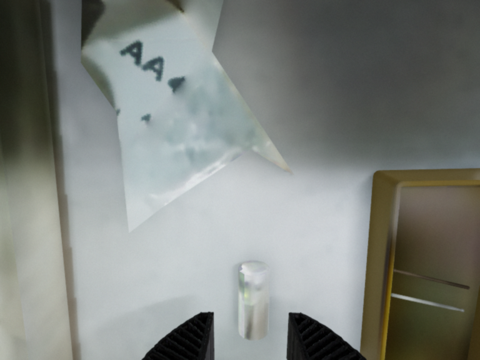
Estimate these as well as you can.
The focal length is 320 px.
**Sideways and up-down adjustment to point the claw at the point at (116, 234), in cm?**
left by 7.3, up by 3.7

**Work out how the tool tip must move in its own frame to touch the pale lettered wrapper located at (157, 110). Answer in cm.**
left by 4.6, up by 10.3, forward by 3.1

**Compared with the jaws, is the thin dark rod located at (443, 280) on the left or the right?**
right

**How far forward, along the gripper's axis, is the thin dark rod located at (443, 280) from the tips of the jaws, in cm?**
2.6

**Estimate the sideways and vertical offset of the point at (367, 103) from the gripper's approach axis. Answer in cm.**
right by 5.8, up by 10.7

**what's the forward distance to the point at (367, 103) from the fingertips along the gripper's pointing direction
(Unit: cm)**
3.4

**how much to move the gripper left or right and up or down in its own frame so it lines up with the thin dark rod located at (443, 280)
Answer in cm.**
right by 10.5, up by 1.3

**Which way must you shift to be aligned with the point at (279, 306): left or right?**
right

